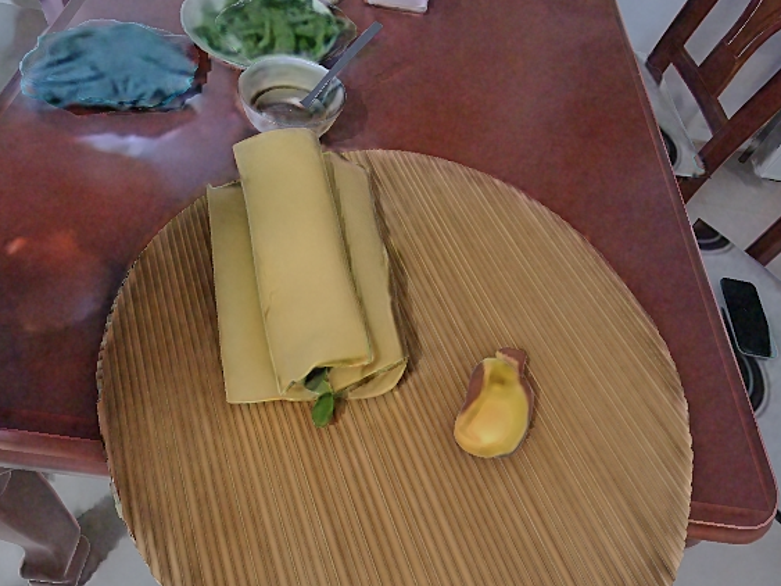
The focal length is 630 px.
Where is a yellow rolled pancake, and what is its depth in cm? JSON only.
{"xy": [301, 328], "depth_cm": 46.5}
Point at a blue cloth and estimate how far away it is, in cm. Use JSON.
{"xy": [68, 63], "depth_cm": 65.2}
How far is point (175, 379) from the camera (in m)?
0.47
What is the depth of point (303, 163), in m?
0.57
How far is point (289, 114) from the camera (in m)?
0.68
